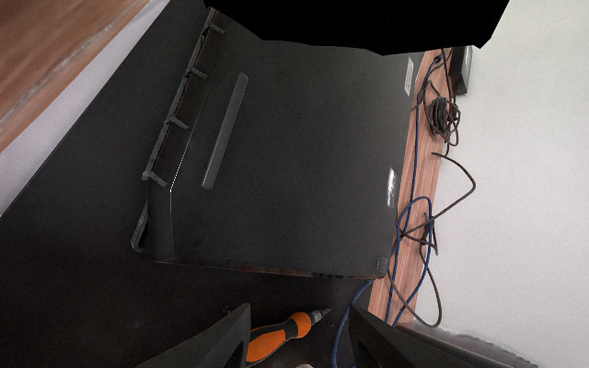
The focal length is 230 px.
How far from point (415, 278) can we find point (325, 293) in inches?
9.84

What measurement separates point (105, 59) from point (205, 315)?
15.2 centimetres

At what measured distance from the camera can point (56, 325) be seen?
0.328 ft

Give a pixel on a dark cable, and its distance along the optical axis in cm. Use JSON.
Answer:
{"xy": [469, 192], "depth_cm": 34.3}

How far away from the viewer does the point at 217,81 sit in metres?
0.124

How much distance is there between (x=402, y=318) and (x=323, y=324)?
8.12 inches

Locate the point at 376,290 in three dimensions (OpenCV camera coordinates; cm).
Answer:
(10.7, 13.9, 30.1)

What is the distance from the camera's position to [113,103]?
0.114m

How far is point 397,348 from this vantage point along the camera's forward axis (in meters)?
0.061

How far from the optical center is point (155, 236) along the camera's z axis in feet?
0.358

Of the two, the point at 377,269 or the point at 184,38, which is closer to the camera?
the point at 184,38

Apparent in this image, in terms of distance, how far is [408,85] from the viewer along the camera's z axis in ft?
0.987

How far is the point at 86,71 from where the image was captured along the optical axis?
109 millimetres

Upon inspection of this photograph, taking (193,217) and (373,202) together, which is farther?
(373,202)

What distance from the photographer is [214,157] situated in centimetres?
12.1

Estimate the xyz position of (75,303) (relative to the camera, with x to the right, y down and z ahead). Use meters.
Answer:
(-0.099, 0.054, 0.104)

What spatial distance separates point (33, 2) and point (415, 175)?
1.396ft

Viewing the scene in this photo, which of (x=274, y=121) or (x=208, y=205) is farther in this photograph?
(x=274, y=121)
